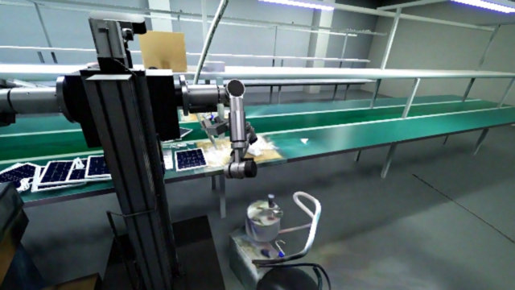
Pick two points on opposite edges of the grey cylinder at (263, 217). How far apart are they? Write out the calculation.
True size ≈ 23.2 cm
Edges: (263, 199), (263, 241)
Size in pixels = 241 − 199 = 42 px
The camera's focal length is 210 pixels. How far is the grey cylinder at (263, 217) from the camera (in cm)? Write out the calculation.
Distance = focal length × true size ÷ size in pixels = 210 × 23.2 ÷ 42 = 116.0 cm
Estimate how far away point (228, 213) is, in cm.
177.9
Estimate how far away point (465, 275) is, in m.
1.374
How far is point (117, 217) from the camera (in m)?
1.680
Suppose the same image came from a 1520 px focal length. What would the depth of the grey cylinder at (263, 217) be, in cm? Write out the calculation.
Distance = focal length × true size ÷ size in pixels = 1520 × 23.2 ÷ 42 = 839.6 cm
